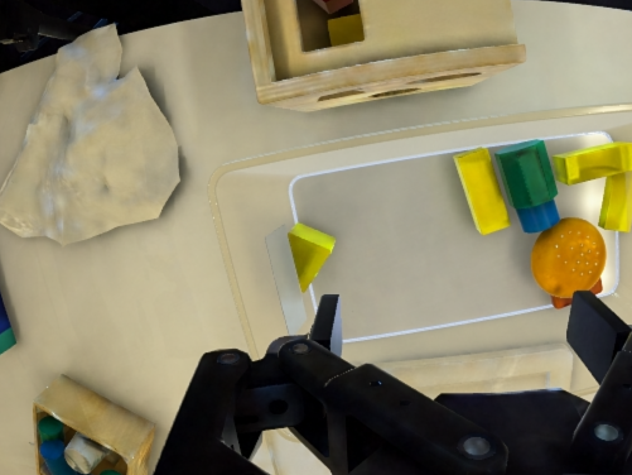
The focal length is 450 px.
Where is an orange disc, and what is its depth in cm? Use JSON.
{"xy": [554, 258], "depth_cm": 34.8}
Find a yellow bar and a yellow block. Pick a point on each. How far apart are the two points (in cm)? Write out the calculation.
Yellow bar: pixel (471, 173), depth ≈ 34.2 cm
Yellow block: pixel (594, 163), depth ≈ 33.5 cm
Difference across the image ≈ 10.4 cm
Depth difference = 34.2 - 33.5 = 0.7 cm
Total distance = √(difference across the image² + depth difference²) = √(10.4² + 0.7²) = 10.4 cm
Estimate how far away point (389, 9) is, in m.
0.21
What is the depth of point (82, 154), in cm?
33.5
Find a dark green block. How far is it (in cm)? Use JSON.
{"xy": [522, 168], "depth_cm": 32.6}
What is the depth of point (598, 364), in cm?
13.6
